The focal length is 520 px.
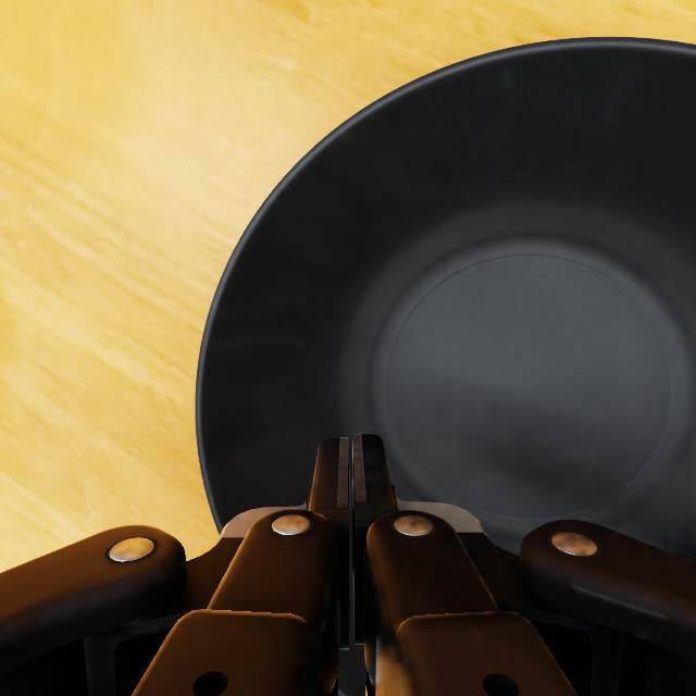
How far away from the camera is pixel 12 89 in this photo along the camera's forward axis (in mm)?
209

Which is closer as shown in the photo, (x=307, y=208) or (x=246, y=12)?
(x=307, y=208)

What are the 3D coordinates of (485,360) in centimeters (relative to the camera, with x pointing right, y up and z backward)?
(4.6, -0.4, -17.2)

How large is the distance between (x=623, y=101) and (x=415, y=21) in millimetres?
83

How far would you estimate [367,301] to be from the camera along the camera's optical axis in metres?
0.174

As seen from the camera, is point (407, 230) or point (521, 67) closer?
point (521, 67)

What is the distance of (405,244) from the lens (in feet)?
0.544

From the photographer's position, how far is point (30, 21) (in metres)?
0.203

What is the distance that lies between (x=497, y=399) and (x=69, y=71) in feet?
0.671

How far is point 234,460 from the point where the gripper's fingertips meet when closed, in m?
0.046

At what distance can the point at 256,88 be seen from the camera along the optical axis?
7.18 inches

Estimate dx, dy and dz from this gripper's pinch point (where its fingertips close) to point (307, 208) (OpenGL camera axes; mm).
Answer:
(-11, 65, -18)

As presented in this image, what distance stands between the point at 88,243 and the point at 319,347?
0.112 metres

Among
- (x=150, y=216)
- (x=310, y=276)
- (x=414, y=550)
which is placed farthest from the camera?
(x=150, y=216)

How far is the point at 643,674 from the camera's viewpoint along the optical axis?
0.204 ft

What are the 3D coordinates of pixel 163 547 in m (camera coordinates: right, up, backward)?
(-0.022, -0.024, -0.061)

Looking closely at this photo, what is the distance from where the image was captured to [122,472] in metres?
0.222

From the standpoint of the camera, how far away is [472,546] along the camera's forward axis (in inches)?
2.77

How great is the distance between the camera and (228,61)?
0.184m

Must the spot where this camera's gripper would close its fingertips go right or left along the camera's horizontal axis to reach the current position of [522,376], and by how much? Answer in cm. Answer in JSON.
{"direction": "right", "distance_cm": 5.7}

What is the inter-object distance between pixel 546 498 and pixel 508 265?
0.079 meters

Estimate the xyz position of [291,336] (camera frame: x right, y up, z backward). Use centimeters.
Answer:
(-1.7, 0.4, -16.0)

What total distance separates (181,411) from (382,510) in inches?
6.05

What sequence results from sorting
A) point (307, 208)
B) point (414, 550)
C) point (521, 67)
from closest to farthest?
point (414, 550) → point (521, 67) → point (307, 208)

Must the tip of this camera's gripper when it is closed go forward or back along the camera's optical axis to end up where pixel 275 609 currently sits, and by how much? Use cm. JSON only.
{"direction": "back", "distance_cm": 6.2}

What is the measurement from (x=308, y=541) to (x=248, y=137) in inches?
6.34
